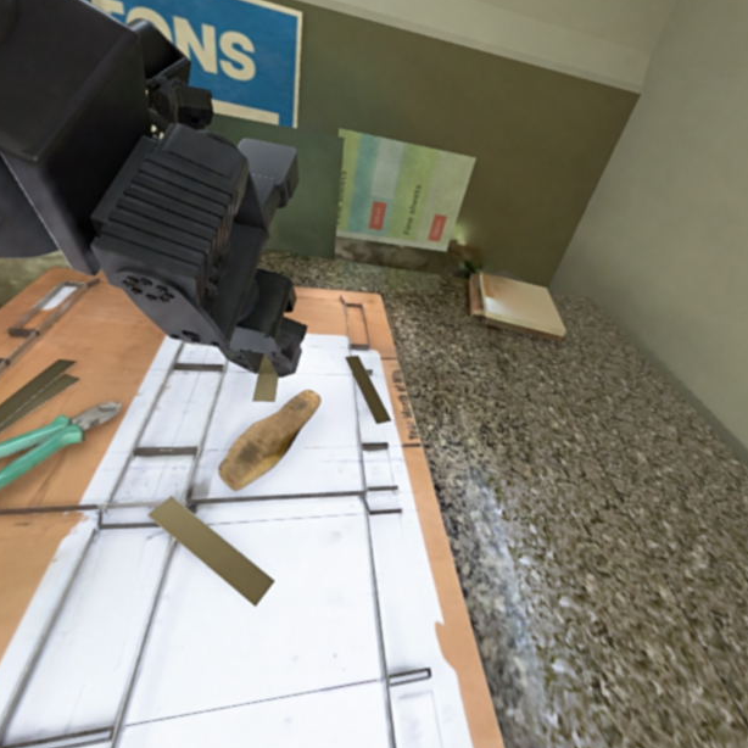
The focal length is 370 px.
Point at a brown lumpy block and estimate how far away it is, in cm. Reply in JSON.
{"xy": [246, 450], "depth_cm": 39.9}
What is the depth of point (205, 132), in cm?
21.0
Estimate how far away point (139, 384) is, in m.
0.48
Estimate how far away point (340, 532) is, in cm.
37.4
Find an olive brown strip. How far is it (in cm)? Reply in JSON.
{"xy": [224, 552], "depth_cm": 33.5}
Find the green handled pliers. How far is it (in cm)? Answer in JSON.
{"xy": [65, 426], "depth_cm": 39.5}
